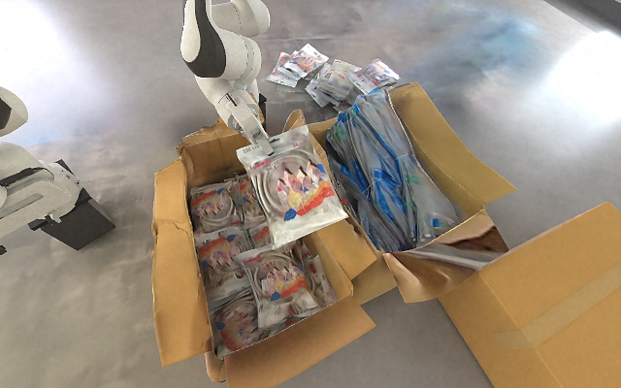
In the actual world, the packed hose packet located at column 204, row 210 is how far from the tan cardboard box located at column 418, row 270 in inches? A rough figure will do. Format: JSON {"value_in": 29}
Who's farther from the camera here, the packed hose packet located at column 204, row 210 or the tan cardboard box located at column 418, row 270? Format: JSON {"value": "packed hose packet"}
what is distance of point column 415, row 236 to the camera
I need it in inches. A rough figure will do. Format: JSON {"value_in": 37}
